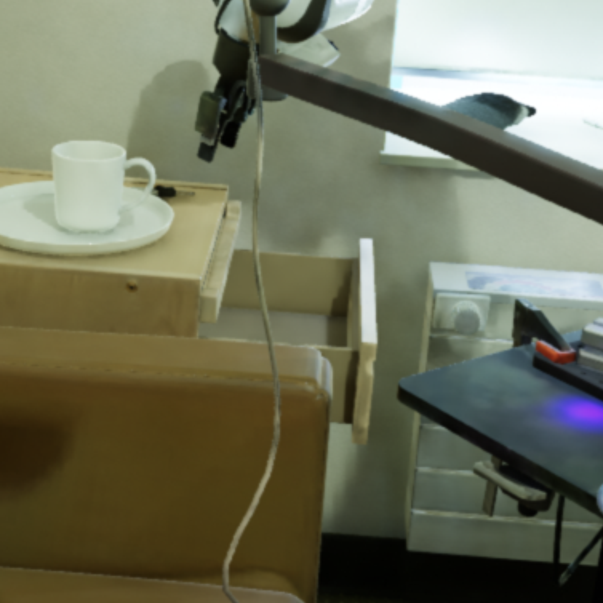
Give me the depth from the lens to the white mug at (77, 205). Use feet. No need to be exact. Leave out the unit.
6

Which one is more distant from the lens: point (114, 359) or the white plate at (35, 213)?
white plate at (35, 213)

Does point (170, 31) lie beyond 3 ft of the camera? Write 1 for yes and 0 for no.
1

